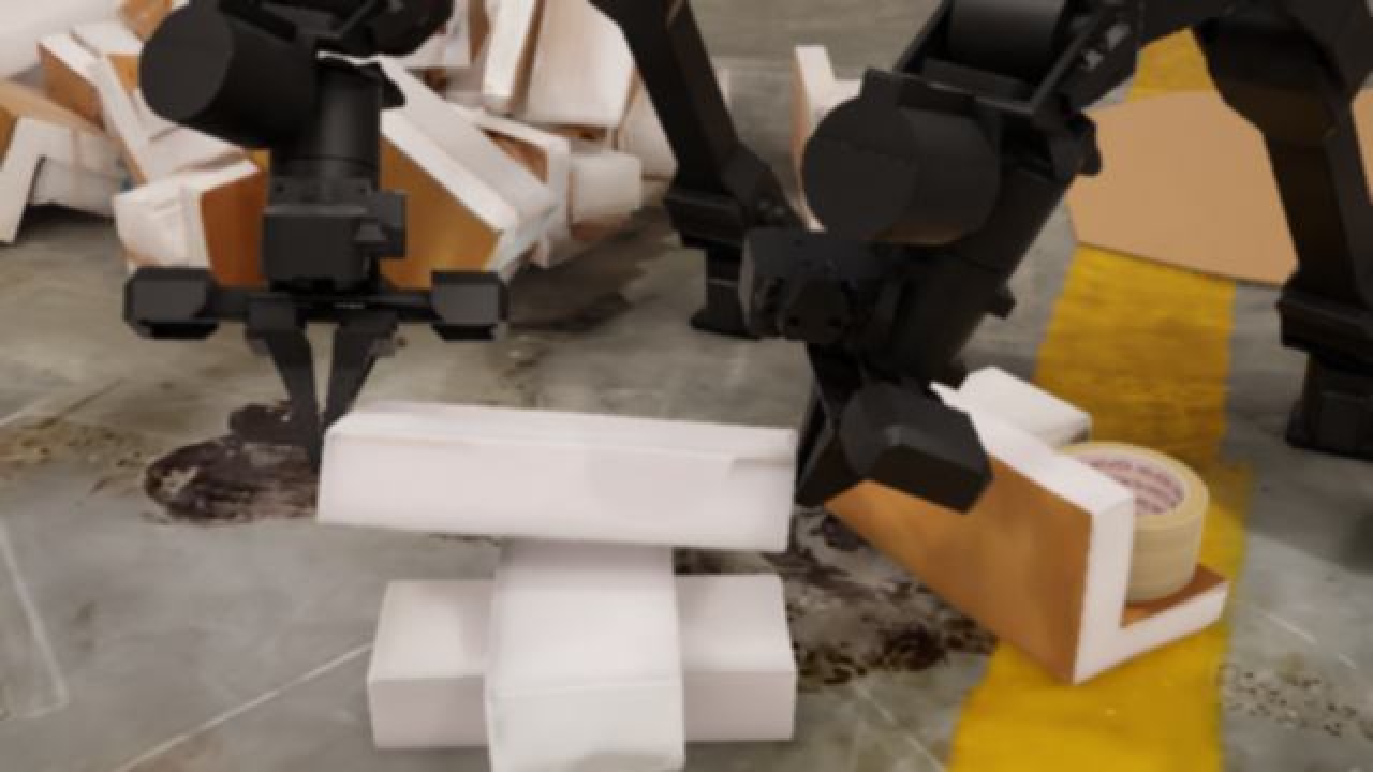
Prompt: How much does the white block at x=730, y=464 measure along its longest side?
Response: approx. 8.9 in

Prompt: I want to know how far the white block at x=730, y=464 is from the camera.
Response: approx. 29.8 in

